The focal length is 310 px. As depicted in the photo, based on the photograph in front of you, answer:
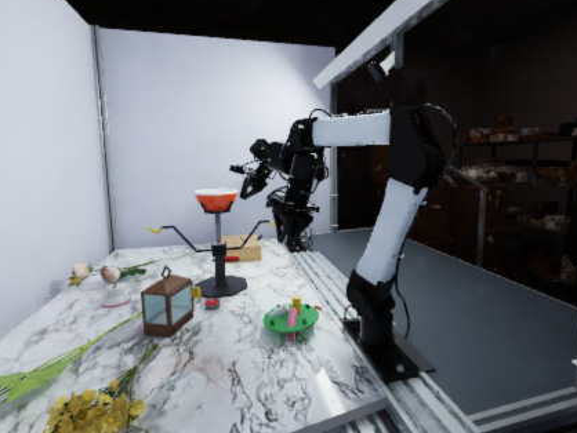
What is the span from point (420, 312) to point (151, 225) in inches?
47.80

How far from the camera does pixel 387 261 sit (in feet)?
1.819

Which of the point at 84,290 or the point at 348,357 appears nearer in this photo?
the point at 348,357

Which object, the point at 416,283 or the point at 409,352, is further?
the point at 416,283

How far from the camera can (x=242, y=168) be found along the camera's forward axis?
1.179 m

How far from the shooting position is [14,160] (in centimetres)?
82.7

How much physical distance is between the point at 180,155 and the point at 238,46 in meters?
0.572

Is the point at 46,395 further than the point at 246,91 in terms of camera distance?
No

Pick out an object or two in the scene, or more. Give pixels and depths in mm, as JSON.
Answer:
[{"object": "pedestal", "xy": [210, 287], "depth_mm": 929}, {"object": "pale roses", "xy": [113, 273], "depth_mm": 976}, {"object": "lantern", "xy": [171, 310], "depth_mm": 685}, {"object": "orange bowl", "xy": [220, 202], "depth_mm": 849}, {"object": "green disc", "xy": [301, 319], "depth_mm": 682}, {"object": "yellow flowers", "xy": [73, 424], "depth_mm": 425}]

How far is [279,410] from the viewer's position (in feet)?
1.571

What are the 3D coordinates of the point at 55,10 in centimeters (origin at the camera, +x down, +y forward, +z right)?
(-68.2, 103.6, -75.7)

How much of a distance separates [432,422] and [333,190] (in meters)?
1.228

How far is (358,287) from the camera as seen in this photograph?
58.5cm

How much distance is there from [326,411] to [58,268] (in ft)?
3.139

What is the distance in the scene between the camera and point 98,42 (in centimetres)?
129.9

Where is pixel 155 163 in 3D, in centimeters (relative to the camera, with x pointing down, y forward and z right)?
(-24.9, 144.2, -59.6)

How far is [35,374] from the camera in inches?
21.57

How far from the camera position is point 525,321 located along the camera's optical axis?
679 millimetres
